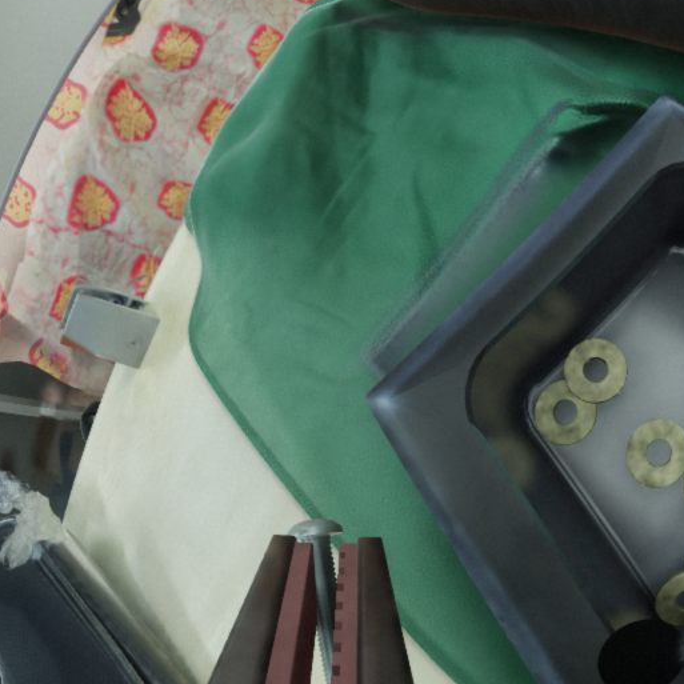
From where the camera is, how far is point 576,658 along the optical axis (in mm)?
60

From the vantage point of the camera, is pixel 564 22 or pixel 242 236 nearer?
pixel 564 22

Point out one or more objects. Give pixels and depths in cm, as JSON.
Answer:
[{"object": "gold washer", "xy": [572, 375], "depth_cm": 10.2}, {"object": "grey metal bracket", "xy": [110, 338], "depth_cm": 26.1}]

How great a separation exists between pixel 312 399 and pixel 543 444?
0.092 metres

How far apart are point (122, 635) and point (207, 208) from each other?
0.250 meters

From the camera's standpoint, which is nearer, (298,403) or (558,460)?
(558,460)

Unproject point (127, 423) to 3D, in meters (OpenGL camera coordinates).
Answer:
(-0.154, -0.059, -0.281)

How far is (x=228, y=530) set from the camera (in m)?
0.189

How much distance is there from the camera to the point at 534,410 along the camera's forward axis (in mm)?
111

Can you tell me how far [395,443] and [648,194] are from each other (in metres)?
0.082

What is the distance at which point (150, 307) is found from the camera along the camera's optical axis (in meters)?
0.286

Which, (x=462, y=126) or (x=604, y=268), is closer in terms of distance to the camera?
(x=604, y=268)

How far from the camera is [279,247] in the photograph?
189 mm

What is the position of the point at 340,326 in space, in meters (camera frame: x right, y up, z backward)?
(-0.001, 0.006, -0.169)

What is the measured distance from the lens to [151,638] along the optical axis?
7.77 inches

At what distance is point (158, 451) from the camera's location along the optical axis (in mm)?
244

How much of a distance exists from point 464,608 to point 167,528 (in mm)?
180

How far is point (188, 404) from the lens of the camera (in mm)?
231
